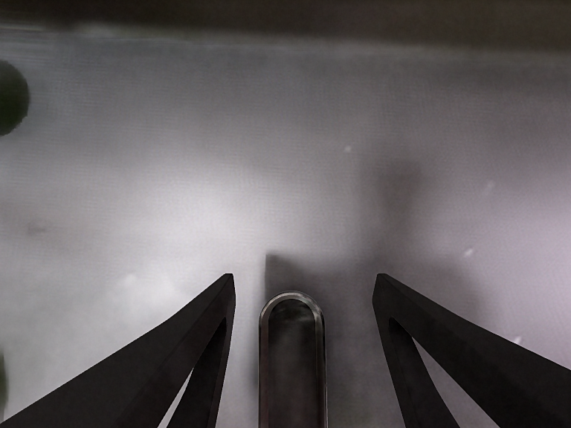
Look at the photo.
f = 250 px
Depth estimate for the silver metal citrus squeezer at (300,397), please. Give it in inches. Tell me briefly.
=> The z-distance from the camera to the silver metal citrus squeezer at (300,397) is 4.0 inches.
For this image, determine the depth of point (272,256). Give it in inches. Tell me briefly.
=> In camera coordinates, point (272,256) has a depth of 5.1 inches.
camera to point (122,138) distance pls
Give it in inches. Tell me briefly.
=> The distance between the lens and point (122,138) is 5.3 inches.
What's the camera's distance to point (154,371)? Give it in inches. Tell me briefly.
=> The depth of point (154,371) is 1.6 inches.
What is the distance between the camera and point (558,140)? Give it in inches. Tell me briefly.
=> From where the picture was taken, point (558,140) is about 5.3 inches away.
